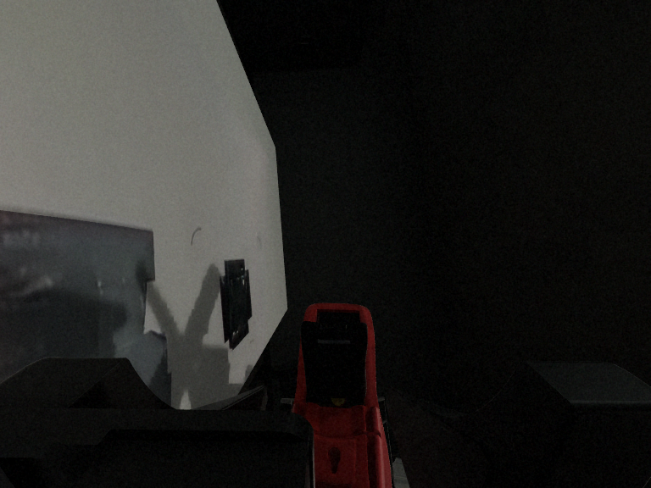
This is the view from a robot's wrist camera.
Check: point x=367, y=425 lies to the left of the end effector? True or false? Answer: False.
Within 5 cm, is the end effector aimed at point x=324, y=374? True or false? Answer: True.
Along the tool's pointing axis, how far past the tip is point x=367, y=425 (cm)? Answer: 1.9 cm.
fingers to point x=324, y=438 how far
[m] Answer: 0.060 m.
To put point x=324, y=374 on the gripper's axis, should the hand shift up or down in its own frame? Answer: Down.
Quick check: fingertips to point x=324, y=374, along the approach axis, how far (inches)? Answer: 1.3 in.
